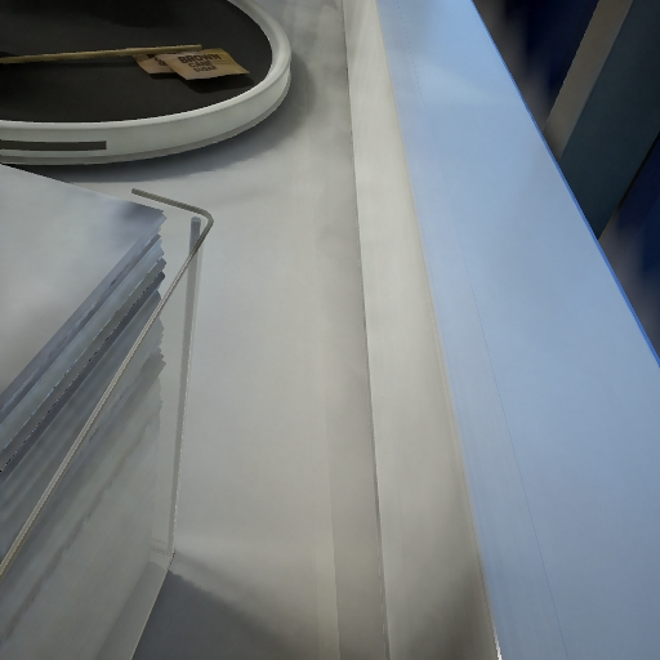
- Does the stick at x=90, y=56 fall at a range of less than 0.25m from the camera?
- No
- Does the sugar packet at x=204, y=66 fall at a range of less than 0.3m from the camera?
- No
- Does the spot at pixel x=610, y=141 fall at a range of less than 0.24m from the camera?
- No
